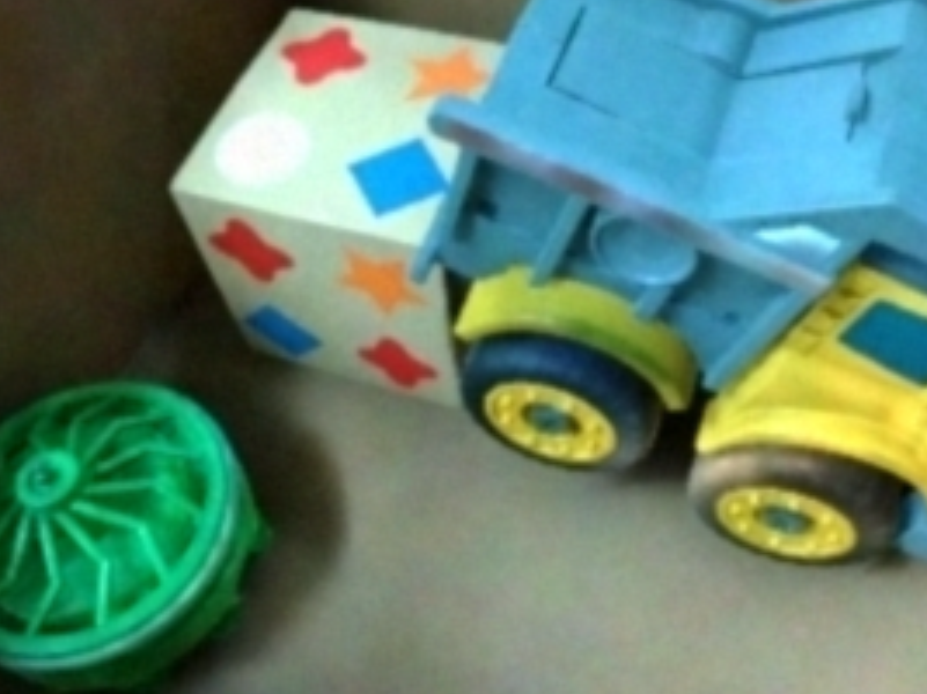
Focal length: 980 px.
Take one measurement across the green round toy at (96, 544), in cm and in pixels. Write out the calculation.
True span ≈ 5.1 cm
Edge pixels: (3, 425), (183, 655)
Apparent span = sqrt((183 - 3)^2 + (655 - 425)^2) = 292 px
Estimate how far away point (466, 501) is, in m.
0.182
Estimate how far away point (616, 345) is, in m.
0.139
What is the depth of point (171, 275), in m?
0.211
